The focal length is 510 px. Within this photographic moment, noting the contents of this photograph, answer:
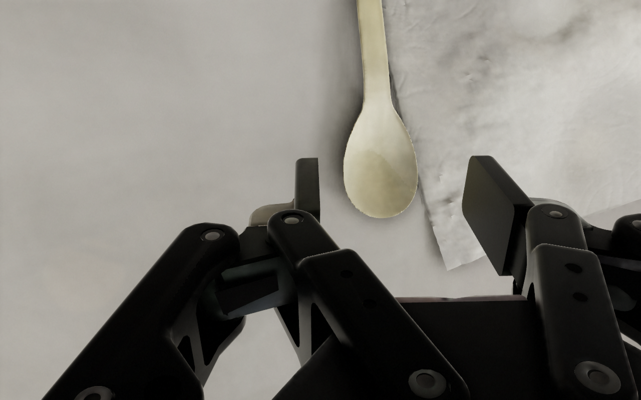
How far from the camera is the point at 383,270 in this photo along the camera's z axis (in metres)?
0.246

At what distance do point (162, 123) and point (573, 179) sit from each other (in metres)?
0.200

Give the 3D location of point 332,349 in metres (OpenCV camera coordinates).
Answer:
(0.002, 0.026, 0.088)

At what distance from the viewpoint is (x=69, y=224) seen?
0.224m

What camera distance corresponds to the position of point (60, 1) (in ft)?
0.714

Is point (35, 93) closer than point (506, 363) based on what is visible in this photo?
No

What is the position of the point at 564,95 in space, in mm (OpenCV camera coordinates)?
(119, -51, 250)

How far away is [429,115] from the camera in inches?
9.56

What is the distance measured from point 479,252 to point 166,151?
15.5 centimetres

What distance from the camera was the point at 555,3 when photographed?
24.8 centimetres

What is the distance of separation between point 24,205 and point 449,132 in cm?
19.4

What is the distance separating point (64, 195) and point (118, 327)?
0.516 ft

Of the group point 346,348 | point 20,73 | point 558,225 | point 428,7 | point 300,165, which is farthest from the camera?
point 428,7

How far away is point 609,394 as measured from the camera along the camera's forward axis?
71 millimetres

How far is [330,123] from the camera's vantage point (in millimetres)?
237

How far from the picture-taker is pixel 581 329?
0.082 meters

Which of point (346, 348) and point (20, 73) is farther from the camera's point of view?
point (20, 73)
